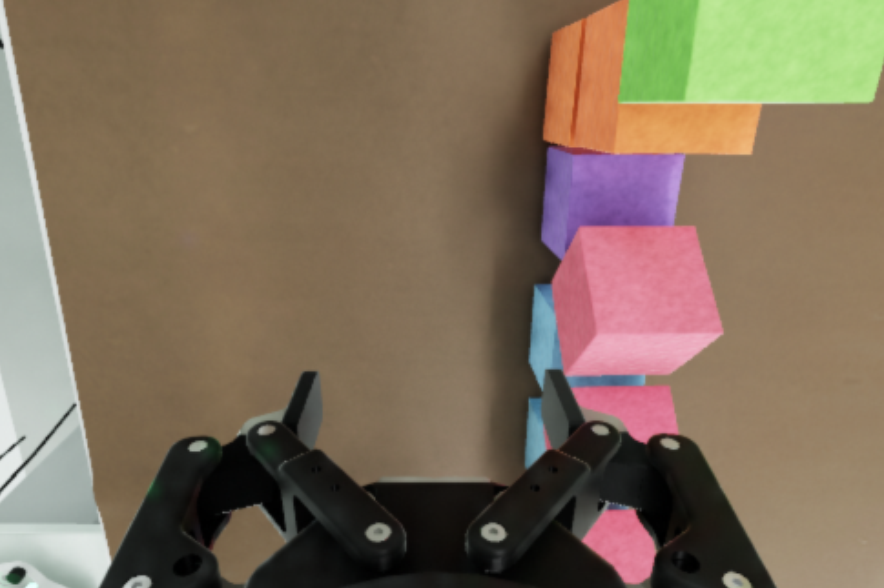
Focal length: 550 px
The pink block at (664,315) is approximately 8.6 cm in width.
